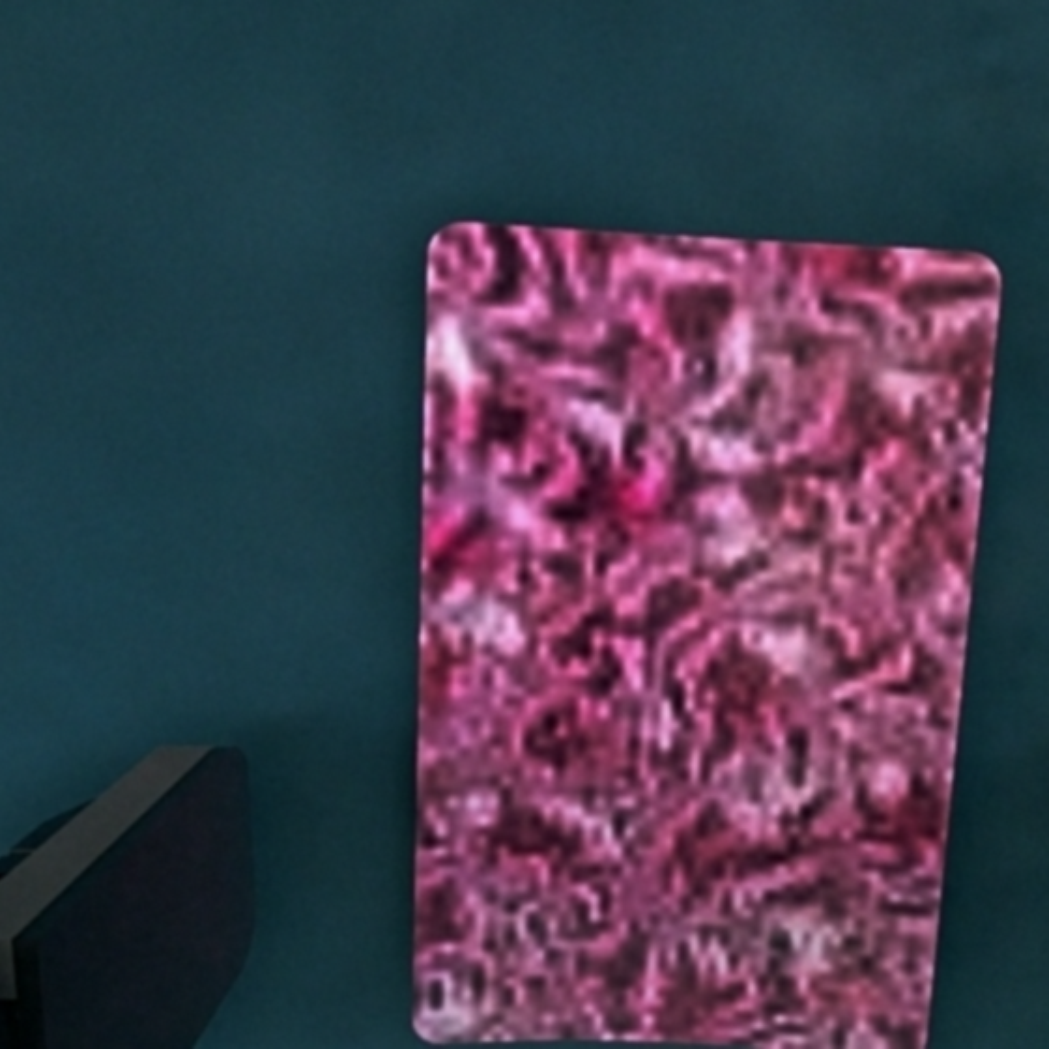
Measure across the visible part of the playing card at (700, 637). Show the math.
Physical span ≈ 8.6 cm
Edge pixels: (685, 1042), (715, 237)
Span in the image = √((715 − 685)² + (1042 − 237)²) = 806 px
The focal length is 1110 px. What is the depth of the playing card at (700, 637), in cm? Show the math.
Depth = focal length × physical span ÷ span in the image = 1110 × 8.6 ÷ 806 = 11.8 cm
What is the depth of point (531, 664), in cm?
11.4
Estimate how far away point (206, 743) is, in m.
0.118
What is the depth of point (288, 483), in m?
0.113
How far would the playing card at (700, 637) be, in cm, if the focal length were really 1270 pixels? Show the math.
Depth = focal length × physical span ÷ span in the image = 1270 × 8.6 ÷ 806 = 13.6 cm
